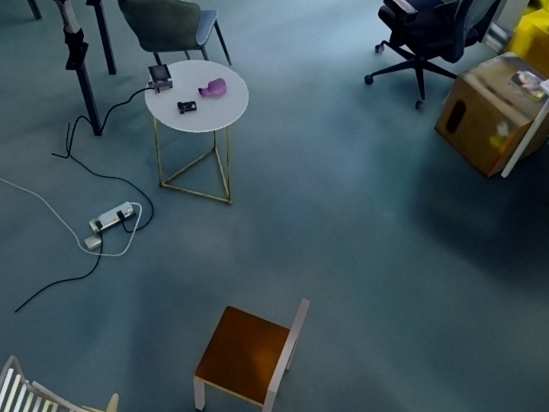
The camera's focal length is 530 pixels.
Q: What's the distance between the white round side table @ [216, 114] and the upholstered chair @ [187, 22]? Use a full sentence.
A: The 3D distance between the white round side table @ [216, 114] and the upholstered chair @ [187, 22] comes to 2.3 feet.
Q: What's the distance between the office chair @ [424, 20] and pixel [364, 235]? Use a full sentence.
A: The 3D distance between the office chair @ [424, 20] and pixel [364, 235] comes to 5.0 feet.
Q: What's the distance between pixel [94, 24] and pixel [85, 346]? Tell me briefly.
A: The 3D distance between pixel [94, 24] and pixel [85, 346] comes to 8.2 feet.
